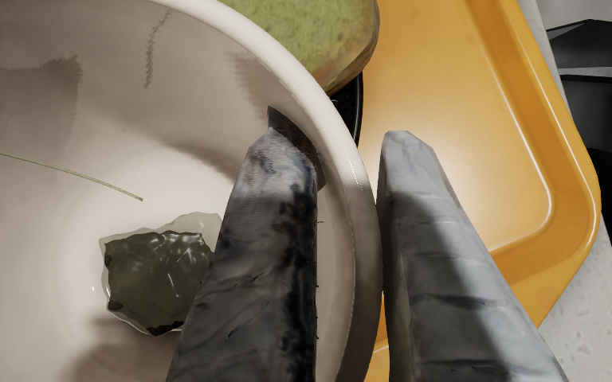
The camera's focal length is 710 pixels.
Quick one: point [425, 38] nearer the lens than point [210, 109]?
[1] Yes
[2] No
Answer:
[2]
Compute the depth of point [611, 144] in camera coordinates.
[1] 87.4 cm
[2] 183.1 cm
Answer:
[1]
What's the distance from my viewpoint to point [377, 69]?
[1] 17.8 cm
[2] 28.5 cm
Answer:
[2]
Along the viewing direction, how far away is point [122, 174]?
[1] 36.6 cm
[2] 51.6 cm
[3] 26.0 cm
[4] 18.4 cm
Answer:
[4]
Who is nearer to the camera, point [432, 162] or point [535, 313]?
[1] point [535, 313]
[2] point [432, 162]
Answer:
[2]
